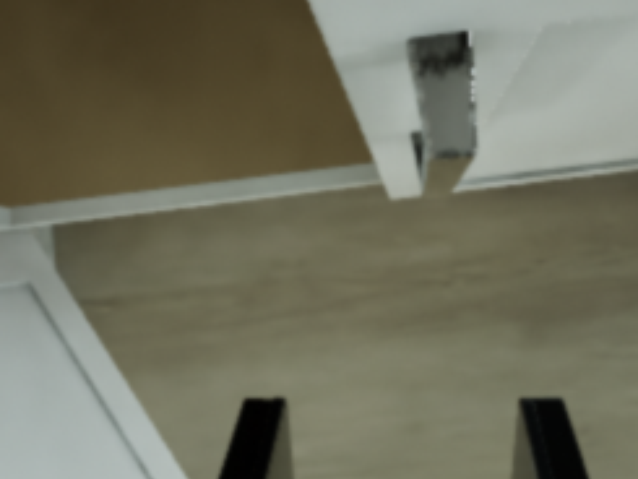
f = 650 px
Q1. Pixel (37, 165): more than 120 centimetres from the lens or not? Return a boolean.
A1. False

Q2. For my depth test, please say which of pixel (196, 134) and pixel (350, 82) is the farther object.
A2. Pixel (196, 134).

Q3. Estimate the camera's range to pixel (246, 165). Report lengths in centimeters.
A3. 66.4 centimetres.

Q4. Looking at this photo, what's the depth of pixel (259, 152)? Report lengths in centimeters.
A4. 66.2 centimetres.

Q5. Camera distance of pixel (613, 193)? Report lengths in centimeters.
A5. 74.2 centimetres.

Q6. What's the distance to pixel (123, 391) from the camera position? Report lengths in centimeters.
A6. 69.6 centimetres.

